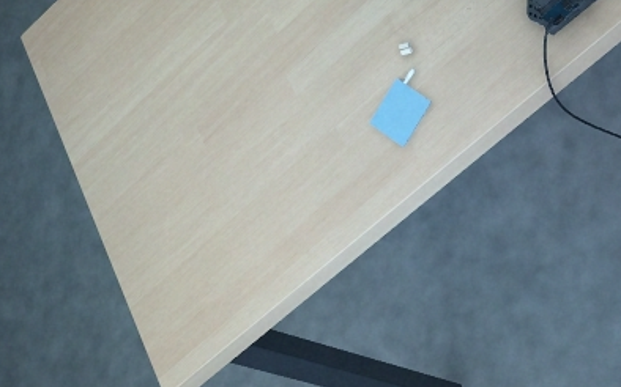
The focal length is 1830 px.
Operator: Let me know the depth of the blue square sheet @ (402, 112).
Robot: About 261 cm.
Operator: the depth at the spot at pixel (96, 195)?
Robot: Estimated at 295 cm.
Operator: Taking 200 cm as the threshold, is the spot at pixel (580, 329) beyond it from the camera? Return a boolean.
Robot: true
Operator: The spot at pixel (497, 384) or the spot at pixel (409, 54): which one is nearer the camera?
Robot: That would be the spot at pixel (409, 54).
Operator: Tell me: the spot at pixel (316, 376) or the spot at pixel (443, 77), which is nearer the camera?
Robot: The spot at pixel (443, 77) is nearer the lens.
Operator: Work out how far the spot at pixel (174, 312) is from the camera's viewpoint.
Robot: Roughly 279 cm.
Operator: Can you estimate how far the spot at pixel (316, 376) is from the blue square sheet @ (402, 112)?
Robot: approx 58 cm
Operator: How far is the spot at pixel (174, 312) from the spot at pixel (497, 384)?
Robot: Straight line: 76 cm.
